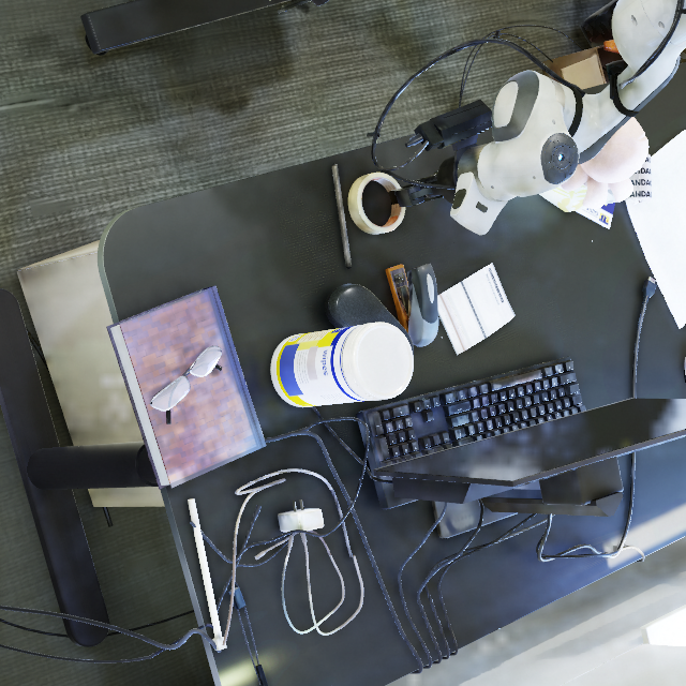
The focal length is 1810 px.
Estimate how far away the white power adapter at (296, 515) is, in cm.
271.5
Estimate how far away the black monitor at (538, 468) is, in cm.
284.4
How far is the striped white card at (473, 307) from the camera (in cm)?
306.8
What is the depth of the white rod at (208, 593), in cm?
257.9
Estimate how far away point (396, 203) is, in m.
2.78
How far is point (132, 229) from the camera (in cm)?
254.7
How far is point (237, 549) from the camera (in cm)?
260.7
